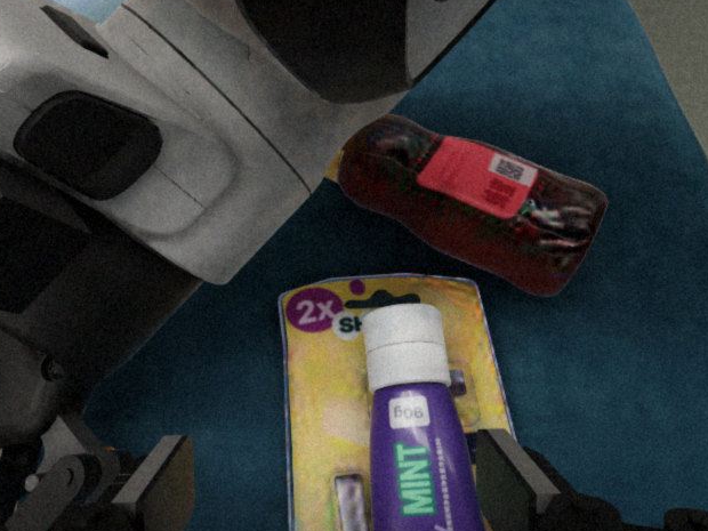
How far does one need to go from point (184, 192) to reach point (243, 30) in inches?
2.19

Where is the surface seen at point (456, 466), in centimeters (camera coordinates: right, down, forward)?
(3.6, 7.1, 18.6)

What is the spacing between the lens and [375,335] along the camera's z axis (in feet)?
0.678

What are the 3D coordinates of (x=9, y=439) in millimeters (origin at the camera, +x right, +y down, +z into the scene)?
(-109, 55, 160)

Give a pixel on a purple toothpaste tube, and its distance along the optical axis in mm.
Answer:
[408, 395], 193 mm

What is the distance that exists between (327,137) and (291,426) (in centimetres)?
12.7

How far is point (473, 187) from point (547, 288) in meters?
0.057

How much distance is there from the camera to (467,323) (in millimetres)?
249

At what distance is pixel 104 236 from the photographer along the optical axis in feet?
0.485

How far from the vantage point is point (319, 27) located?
3.71 inches

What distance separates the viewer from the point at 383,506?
0.606 ft

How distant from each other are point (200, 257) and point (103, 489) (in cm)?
7.8

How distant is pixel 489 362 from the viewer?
0.786ft

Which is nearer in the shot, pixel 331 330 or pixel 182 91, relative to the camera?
pixel 182 91

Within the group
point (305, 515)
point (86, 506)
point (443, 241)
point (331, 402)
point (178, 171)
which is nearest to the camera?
point (86, 506)

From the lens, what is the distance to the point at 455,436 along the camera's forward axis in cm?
19.1

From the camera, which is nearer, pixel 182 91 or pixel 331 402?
pixel 182 91

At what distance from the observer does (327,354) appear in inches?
9.48
